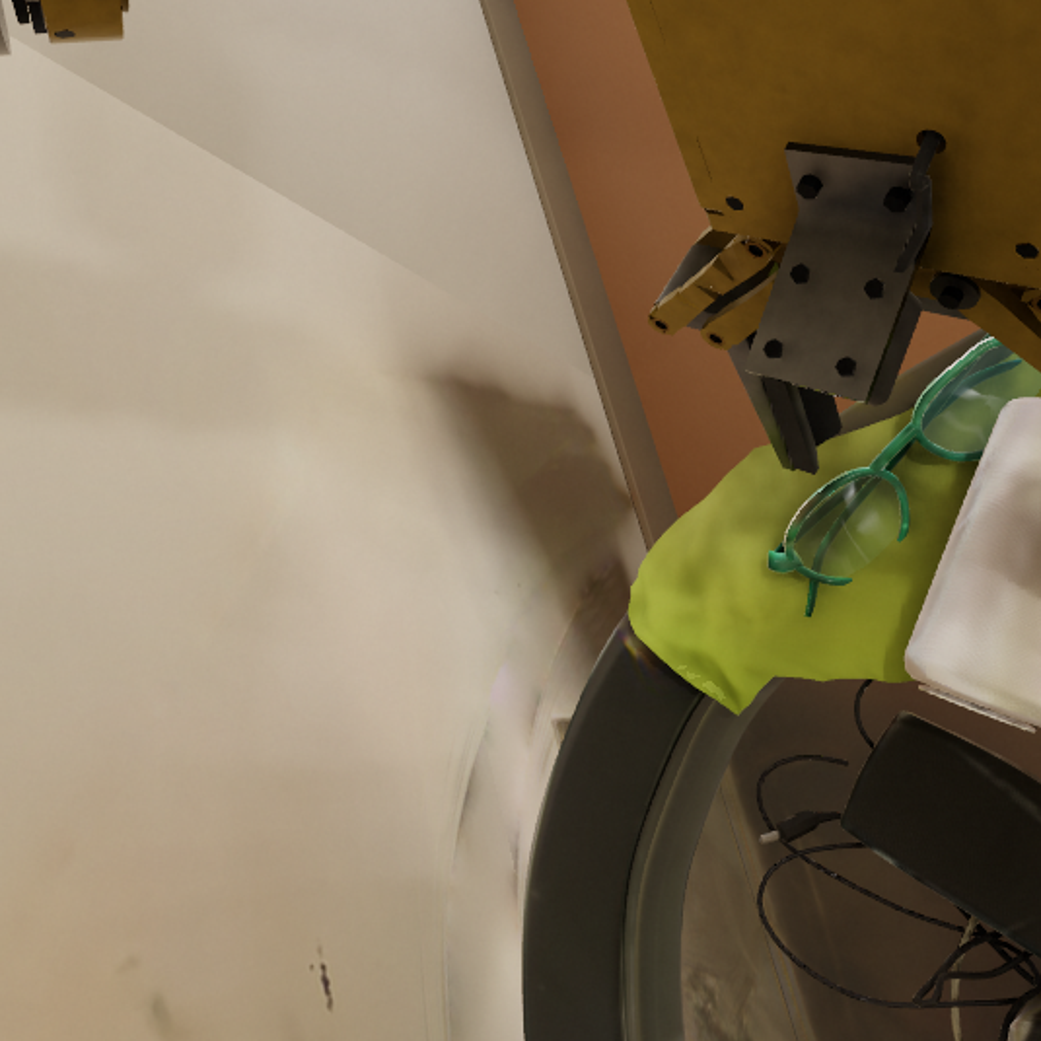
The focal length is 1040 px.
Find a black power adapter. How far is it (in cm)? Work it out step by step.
Location: (1018, 825)
Endpoints: (943, 898), (1024, 768)
Size in pixels = sqrt((1024 - 943)**2 + (898 - 768)**2) = 153 px
Physical size ~ 5.4 cm
Depth = focal length * physical size / size in pixels = 1040 * 5.4 / 153 = 36.7 cm
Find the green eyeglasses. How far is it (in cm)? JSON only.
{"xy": [816, 549], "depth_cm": 42.3}
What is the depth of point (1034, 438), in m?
0.35
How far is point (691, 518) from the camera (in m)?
0.47
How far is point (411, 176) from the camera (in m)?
1.06
